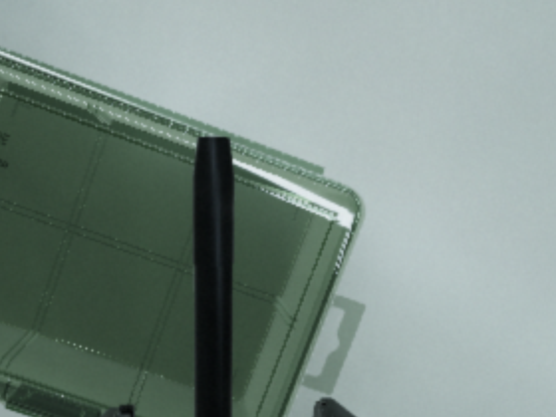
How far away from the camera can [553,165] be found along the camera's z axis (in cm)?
23.0

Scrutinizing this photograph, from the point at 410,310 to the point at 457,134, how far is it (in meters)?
0.089

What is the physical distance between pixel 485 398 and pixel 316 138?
15.6cm

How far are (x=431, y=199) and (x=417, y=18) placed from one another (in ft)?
0.280

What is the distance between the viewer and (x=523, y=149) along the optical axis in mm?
227

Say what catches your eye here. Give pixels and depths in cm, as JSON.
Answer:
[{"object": "black pen", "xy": [219, 221], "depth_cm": 13.3}]

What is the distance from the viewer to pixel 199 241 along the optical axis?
13.4cm

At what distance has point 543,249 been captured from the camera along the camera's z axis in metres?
0.233

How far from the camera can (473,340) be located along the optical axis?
0.756 ft

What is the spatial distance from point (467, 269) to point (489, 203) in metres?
0.034

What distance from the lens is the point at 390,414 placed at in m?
0.226

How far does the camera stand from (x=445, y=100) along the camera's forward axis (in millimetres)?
218

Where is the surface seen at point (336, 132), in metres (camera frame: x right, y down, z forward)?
(0.025, -0.036, 0.210)

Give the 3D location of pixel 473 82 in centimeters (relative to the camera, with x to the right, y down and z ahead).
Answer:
(8.9, -6.0, 22.0)

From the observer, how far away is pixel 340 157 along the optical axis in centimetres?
21.1
